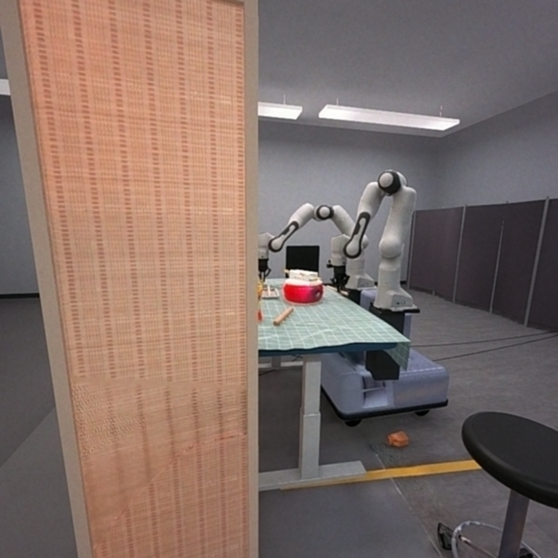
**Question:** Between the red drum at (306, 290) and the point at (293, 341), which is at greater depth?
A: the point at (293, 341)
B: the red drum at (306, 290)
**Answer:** B

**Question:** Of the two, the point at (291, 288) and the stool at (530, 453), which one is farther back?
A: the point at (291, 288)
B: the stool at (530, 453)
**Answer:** A

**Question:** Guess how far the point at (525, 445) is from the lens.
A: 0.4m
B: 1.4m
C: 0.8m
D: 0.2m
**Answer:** C

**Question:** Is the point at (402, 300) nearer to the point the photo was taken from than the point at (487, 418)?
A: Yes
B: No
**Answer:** B

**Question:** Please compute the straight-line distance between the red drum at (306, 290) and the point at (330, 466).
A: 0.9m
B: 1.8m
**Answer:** A

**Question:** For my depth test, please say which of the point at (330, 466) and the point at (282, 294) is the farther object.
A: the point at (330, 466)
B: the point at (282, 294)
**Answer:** B

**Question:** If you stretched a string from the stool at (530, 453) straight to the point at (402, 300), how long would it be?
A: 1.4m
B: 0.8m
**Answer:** B

